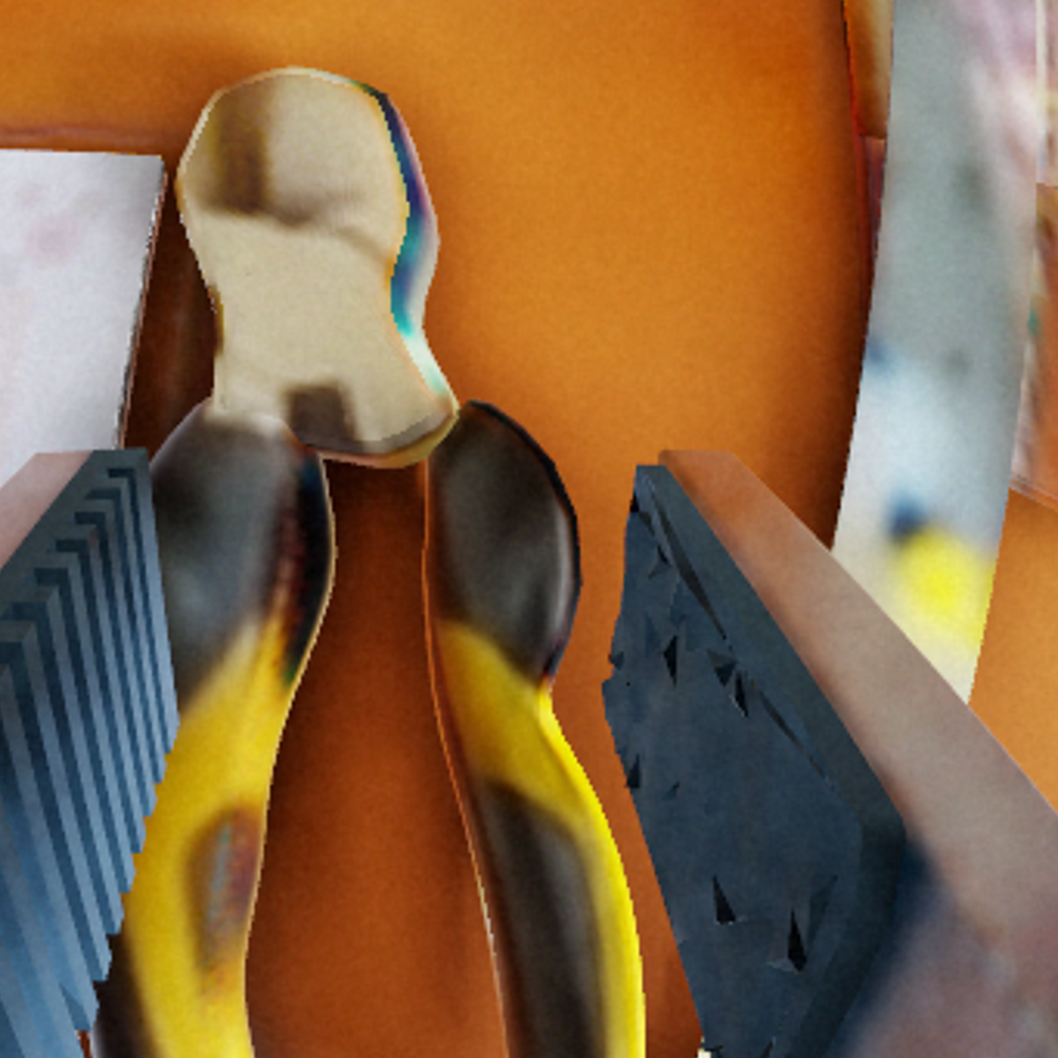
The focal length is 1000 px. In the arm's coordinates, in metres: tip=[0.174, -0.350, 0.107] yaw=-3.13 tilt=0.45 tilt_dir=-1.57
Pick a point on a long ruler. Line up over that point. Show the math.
Long ruler: at (935, 265)
Where the gripper would land: (382, 587)
Offset right in the picture ≈ 0.071 m
Offset up in the picture ≈ 0.042 m
Picture right, in the arm's axes = (cos(yaw), sin(yaw)) = (cos(-3.13), sin(-3.13)) = (-1.000, -0.012)
Picture up, in the arm's axes = (-sin(yaw), cos(yaw)) = (0.012, -1.000)
Move = offset right · picture right + offset up · picture up = 0.071 · (-1.000, -0.012) + 0.042 · (0.012, -1.000) = (-0.070, -0.043) m
Goal = tip + move = (0.174, -0.350) + (-0.070, -0.043) = (0.104, -0.393) m
Distance to move = √((-0.070)² + (-0.043)²) = 0.082 m
Already lined up (within 0.02 m)? 0.082 ≥ 0.02, so no
